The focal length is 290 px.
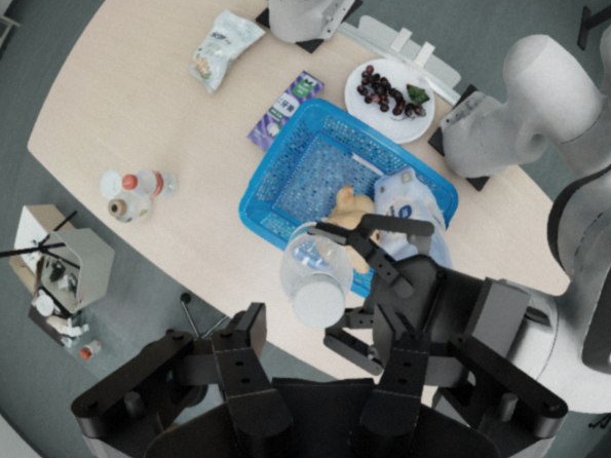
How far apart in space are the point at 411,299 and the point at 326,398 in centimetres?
16.4

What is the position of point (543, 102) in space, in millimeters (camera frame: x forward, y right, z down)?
(245, 282, -153)

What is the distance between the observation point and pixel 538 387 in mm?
58

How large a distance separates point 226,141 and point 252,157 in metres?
0.07

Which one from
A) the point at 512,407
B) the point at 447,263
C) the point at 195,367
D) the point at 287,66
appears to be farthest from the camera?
the point at 287,66

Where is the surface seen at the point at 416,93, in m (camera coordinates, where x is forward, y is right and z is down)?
(0.558, 0.238, -0.293)

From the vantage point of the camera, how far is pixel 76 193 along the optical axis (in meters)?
0.64

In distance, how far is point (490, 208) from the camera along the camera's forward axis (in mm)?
608

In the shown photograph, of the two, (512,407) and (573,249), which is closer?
(512,407)

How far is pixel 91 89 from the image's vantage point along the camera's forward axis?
61.2cm

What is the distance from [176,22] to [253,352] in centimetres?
83.7

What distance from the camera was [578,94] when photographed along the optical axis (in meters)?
0.21

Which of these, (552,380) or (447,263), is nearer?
(552,380)

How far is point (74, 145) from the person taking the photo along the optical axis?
2.063ft

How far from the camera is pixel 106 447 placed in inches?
1.91

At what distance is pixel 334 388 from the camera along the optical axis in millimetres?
75

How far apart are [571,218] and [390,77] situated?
53.2 cm

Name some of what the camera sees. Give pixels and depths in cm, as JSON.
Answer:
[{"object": "clear bottle", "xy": [161, 184], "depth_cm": 54.7}, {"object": "snack bag", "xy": [213, 54], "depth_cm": 55.7}, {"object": "blue basket", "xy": [254, 212], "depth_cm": 55.4}]
